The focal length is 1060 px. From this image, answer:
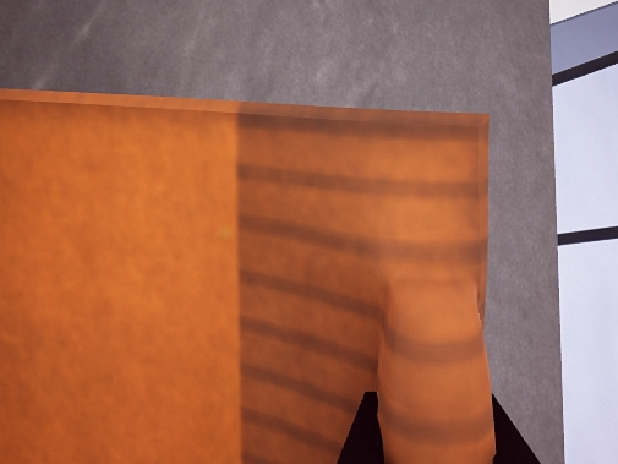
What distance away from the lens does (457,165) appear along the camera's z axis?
129 mm

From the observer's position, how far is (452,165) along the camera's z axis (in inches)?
5.09

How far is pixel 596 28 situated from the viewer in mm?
1558

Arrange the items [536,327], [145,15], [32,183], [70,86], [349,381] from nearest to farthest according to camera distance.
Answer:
[349,381] < [32,183] < [70,86] < [145,15] < [536,327]

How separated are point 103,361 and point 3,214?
26 mm

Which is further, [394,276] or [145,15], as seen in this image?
[145,15]

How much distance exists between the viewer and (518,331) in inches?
24.04

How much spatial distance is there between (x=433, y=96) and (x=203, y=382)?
456 millimetres

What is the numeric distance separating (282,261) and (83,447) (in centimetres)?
5.0

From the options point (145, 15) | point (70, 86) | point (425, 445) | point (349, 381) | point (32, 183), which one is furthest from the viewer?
point (145, 15)

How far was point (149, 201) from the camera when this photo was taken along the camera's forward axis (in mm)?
148

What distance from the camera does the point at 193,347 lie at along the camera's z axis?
0.15 metres

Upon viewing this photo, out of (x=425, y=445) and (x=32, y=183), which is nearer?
(x=425, y=445)

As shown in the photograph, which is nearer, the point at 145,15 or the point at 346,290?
the point at 346,290

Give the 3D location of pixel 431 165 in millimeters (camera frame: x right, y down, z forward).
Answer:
(15, -8, 130)

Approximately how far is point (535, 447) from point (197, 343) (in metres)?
0.49

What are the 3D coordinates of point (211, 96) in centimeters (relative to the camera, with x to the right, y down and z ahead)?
(-4.5, -6.3, 49.2)

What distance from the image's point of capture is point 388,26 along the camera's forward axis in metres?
0.57

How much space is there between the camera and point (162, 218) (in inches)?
5.84

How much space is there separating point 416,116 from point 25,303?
2.66 inches

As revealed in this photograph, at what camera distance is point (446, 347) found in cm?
11.5

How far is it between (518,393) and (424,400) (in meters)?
0.51

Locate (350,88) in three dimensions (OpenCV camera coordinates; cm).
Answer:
(2.1, -7.4, 55.0)
